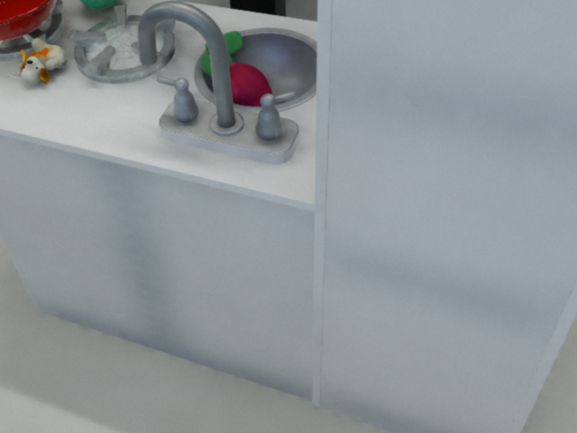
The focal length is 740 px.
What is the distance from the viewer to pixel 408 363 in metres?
0.924

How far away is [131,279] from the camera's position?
1016mm

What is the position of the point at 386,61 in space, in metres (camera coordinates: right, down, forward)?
(0.077, -0.124, 0.604)

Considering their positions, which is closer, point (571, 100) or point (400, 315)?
point (571, 100)

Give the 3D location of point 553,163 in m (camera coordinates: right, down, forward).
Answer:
(0.209, -0.043, 0.627)

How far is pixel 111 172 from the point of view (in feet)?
2.783

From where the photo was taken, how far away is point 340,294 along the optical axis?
2.847ft

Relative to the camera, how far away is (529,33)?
1.797 ft

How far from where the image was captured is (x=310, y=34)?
94.8cm

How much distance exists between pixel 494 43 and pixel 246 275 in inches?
17.74

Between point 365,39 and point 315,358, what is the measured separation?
51.5 centimetres

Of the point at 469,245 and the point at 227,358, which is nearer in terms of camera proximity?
the point at 469,245

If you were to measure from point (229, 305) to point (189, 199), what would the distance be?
199 millimetres

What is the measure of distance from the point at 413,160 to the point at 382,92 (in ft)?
0.250

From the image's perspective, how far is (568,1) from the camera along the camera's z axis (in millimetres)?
521

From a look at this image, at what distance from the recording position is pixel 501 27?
0.551 metres

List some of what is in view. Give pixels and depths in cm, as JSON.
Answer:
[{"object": "tap knob", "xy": [189, 107], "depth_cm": 80.7}, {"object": "tap spout", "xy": [193, 15], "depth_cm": 71.0}]

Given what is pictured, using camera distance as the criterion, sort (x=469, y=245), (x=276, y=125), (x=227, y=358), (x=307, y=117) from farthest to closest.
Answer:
(x=227, y=358)
(x=307, y=117)
(x=276, y=125)
(x=469, y=245)
